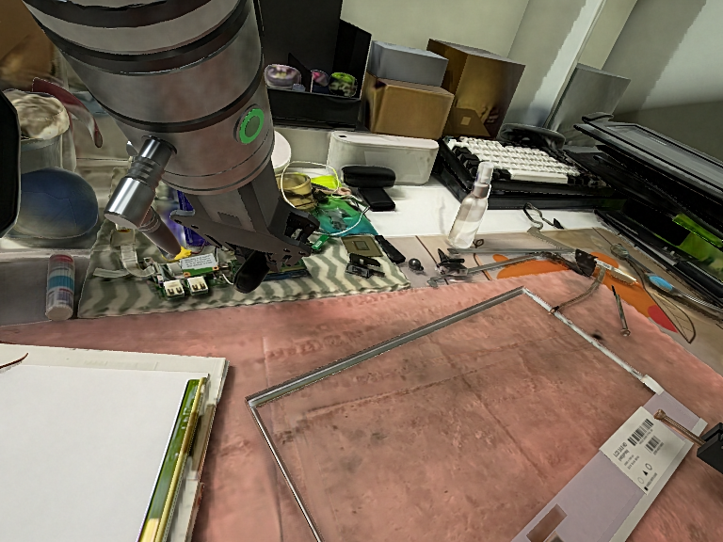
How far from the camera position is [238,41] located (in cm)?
11.1

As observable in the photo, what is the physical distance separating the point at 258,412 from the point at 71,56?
21.5cm

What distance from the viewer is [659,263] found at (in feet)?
1.947

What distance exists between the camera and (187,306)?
31.9 centimetres

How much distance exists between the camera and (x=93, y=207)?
1.144 feet

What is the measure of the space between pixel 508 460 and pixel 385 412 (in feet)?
0.294

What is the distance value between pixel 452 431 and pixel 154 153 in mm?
252

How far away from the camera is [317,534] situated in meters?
0.209

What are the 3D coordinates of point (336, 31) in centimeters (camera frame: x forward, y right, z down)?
(63.8, -4.1, -39.1)

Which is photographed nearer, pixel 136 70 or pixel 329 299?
pixel 136 70

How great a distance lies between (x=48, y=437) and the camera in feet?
0.693

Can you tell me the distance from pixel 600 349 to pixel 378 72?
0.476 m

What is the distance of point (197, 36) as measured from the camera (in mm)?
99

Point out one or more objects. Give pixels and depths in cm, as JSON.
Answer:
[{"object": "black laptop lid", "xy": [679, 166], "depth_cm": 48.8}]

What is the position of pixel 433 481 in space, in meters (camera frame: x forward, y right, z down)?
(0.247, 0.045, 0.132)

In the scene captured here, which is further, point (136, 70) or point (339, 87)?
point (339, 87)

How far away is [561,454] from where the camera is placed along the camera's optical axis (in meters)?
0.281

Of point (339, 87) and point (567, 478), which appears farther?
point (339, 87)
